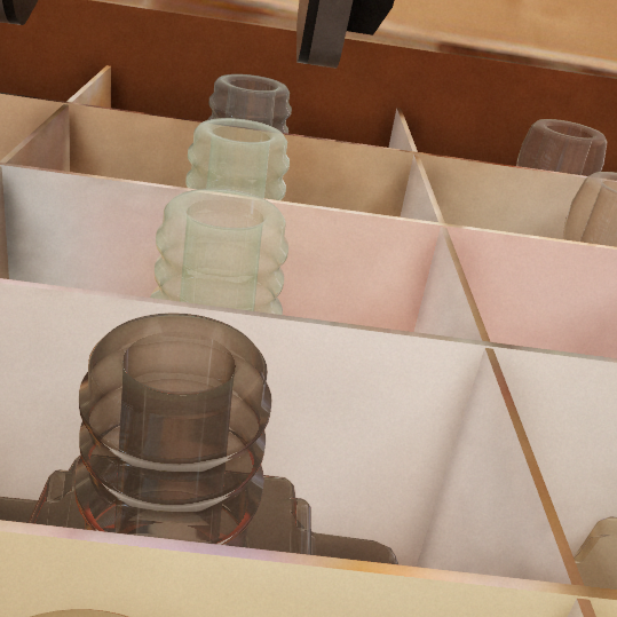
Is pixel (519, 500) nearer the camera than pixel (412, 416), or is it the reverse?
Pixel (519, 500)

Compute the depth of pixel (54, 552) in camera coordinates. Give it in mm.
85 mm

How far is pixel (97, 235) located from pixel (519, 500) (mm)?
122 mm

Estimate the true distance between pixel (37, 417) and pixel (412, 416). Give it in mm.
73 mm

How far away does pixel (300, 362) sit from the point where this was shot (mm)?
138 mm

